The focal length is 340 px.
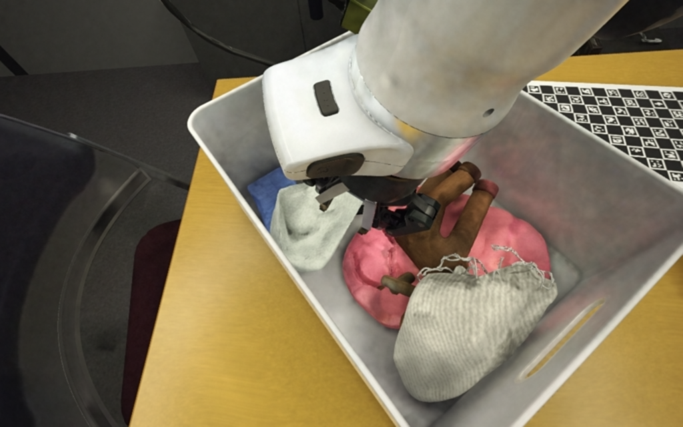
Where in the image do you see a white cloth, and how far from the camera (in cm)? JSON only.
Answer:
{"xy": [467, 319], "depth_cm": 28.4}

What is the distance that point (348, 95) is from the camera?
0.18m

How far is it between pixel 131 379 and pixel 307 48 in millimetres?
1707

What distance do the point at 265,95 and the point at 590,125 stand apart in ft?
1.73

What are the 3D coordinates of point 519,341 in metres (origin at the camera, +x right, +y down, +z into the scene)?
(0.171, 0.123, 0.325)

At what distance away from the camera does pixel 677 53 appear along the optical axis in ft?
1.93

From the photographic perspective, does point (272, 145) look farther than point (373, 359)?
Yes

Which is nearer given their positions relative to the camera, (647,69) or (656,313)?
(656,313)

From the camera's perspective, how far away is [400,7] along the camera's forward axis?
124 millimetres

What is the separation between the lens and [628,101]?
0.52 metres

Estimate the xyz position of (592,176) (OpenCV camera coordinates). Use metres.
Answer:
(0.240, -0.035, 0.323)

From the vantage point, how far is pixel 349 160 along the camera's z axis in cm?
17.9

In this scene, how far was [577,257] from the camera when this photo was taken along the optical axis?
390mm

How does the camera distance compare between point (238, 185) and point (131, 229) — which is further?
point (131, 229)

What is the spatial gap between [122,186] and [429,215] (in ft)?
1.87

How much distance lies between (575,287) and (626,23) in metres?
0.29

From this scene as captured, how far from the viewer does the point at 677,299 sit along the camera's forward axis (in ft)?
1.25

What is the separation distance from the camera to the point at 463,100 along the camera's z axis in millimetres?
144
